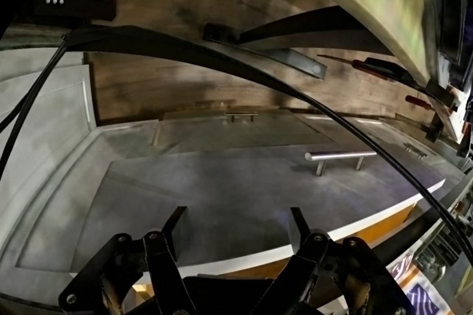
Straight-line range from the fingertips to the surface at (47, 205): 44.6 cm.
The surface at (450, 92) sits 30.0 cm from the gripper's fingertips.
The side of the gripper that the surface at (278, 195) is on is the right.
The fingertips would draw level with the surface at (278, 195) after a forward move of 4.3 cm.
